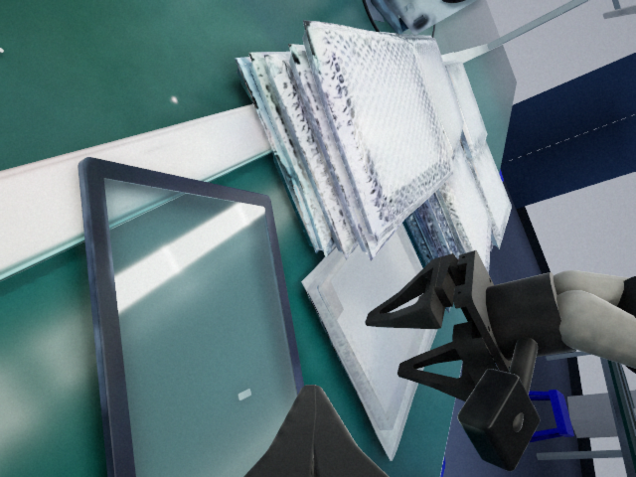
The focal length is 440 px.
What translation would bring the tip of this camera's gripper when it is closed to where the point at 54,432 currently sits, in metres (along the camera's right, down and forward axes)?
(-0.119, 0.047, 0.093)

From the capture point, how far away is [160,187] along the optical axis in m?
0.276

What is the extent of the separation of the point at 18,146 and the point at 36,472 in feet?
0.513

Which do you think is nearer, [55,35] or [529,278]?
[55,35]

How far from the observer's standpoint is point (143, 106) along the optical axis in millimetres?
306

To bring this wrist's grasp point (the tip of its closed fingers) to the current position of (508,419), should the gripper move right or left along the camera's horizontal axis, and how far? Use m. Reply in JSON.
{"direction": "right", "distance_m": 0.111}

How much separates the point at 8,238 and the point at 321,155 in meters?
0.248

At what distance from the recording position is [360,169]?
1.231ft

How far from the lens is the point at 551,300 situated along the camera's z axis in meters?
0.297

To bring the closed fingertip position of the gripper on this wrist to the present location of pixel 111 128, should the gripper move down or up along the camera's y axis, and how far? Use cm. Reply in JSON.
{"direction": "up", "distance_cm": 11.0}

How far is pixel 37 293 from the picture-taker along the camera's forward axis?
214 mm

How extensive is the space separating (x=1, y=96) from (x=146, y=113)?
0.091m

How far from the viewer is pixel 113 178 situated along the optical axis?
24.9 centimetres

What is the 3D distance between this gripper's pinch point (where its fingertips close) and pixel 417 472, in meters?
0.428

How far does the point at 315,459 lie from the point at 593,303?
0.929 feet

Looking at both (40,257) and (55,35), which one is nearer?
(40,257)

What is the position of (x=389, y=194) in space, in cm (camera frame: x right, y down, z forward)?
(6.5, -4.0, 40.5)

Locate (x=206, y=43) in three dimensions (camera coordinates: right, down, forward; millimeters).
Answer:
(-97, -170, 387)

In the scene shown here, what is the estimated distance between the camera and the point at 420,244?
646 mm

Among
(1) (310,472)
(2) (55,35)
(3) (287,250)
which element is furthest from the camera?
(3) (287,250)

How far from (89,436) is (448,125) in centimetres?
58.5

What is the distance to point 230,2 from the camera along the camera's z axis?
43.9 cm

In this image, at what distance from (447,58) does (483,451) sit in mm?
1334

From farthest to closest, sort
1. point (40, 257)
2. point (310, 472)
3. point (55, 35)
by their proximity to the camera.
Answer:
point (55, 35)
point (40, 257)
point (310, 472)

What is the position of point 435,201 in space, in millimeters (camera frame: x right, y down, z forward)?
(165, -52, 622)

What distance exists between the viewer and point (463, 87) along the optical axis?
93.8 cm

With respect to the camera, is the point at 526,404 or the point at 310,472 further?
the point at 526,404
